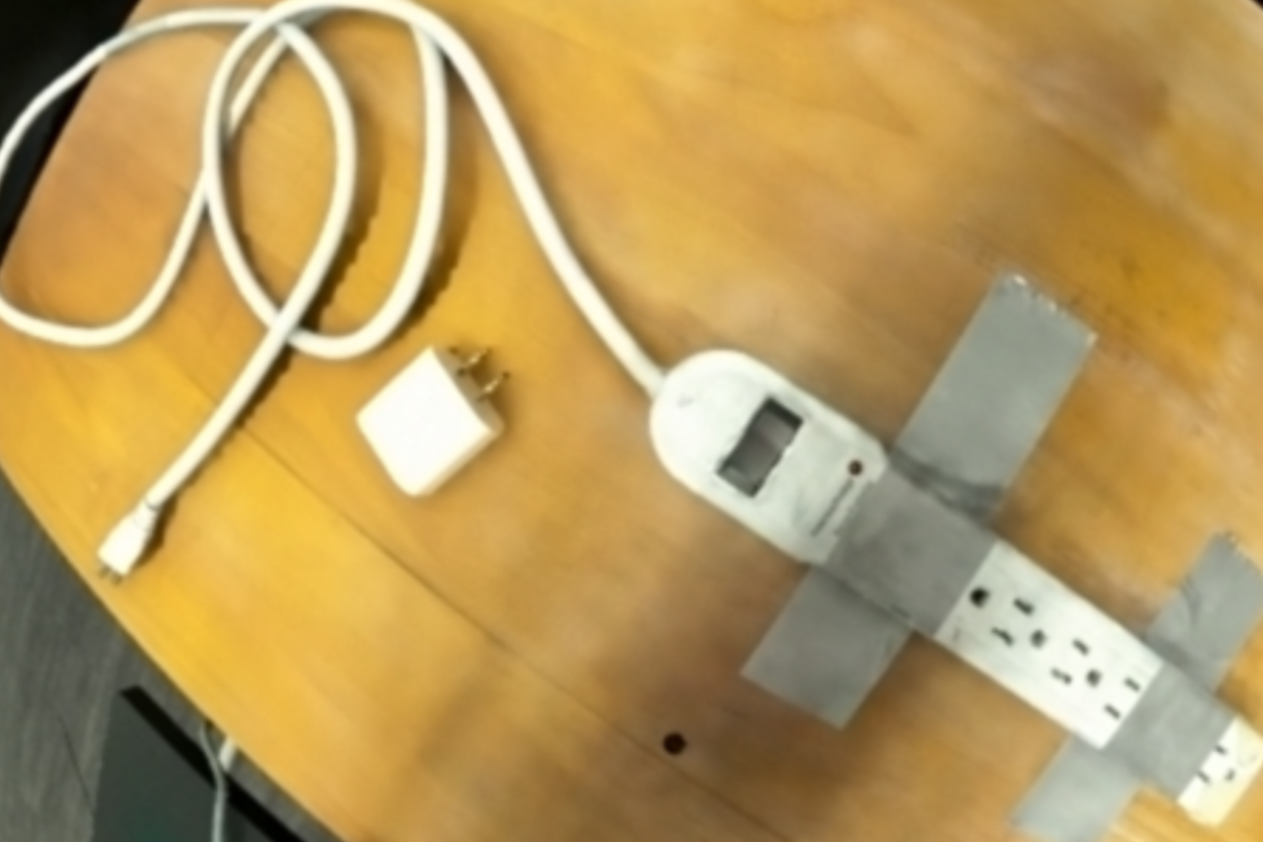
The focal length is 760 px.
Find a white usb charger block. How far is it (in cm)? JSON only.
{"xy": [430, 411], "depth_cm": 27.0}
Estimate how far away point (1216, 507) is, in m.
0.261
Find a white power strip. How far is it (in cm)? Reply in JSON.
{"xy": [716, 388], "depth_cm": 25.6}
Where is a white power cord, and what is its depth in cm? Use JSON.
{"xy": [394, 312], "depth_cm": 27.6}
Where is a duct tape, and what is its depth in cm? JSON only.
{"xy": [914, 546], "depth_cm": 25.1}
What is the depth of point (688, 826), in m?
0.295
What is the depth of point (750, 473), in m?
0.251
